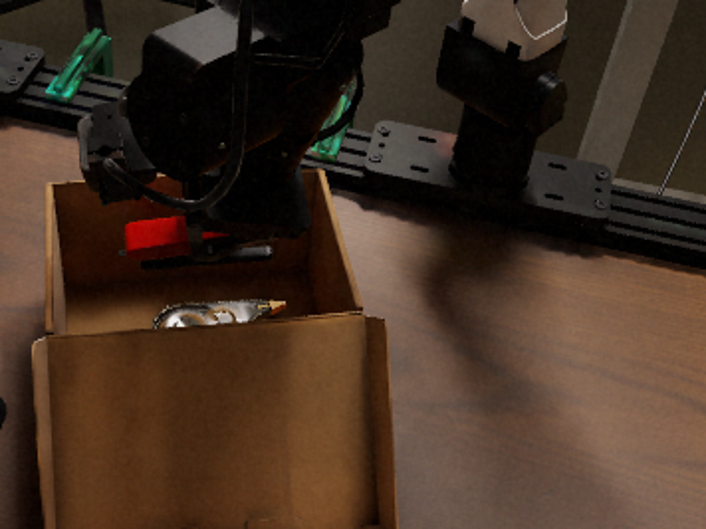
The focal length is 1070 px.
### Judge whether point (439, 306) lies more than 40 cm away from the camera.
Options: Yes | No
Yes

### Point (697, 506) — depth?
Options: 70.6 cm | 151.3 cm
70.6 cm

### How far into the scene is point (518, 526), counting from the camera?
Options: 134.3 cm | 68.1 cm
68.1 cm

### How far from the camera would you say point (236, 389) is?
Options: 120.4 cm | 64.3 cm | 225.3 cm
64.3 cm

